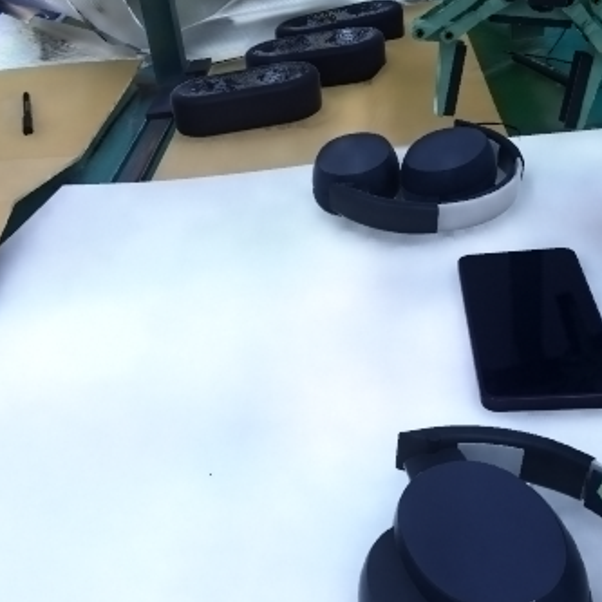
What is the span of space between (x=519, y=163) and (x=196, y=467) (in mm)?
392

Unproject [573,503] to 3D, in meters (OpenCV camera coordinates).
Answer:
(0.133, 0.100, 0.462)

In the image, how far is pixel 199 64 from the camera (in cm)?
118.0

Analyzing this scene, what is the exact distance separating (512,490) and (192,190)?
513 millimetres

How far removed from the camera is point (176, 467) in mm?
513

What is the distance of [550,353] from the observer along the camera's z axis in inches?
21.59

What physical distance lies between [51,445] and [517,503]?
0.944 ft

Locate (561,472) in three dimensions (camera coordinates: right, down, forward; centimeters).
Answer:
(12.3, 8.2, 44.7)

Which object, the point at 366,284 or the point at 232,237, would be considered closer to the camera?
the point at 366,284

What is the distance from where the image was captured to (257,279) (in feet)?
2.249

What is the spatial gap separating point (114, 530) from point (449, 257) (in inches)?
13.15

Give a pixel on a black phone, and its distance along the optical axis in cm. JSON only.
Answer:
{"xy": [526, 349], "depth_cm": 55.4}

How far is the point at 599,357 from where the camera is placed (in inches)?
21.28

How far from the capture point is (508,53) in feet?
3.491

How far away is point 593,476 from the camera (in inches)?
17.15

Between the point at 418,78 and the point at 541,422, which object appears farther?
the point at 418,78

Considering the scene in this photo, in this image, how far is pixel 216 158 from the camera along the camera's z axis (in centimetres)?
91.2

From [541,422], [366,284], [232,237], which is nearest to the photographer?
[541,422]
